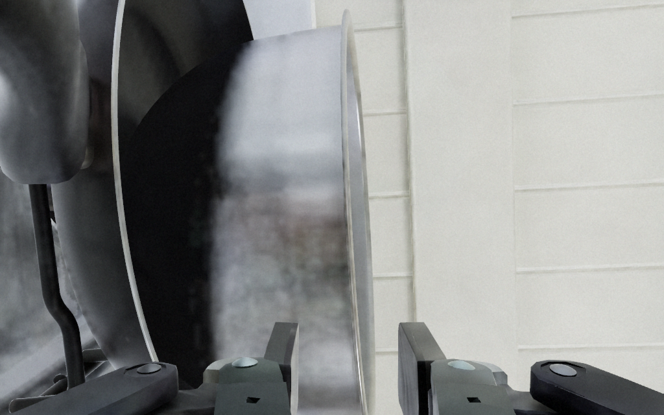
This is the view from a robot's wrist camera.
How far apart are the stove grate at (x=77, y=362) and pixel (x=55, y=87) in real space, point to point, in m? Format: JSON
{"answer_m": 0.162}
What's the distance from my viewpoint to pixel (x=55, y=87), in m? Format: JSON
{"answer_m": 0.116}
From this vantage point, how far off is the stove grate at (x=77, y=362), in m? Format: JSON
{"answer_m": 0.242}
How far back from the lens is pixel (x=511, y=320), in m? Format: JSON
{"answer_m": 0.582}
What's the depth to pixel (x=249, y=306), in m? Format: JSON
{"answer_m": 0.221}
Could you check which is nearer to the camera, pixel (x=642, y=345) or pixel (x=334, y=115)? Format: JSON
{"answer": "pixel (x=334, y=115)"}
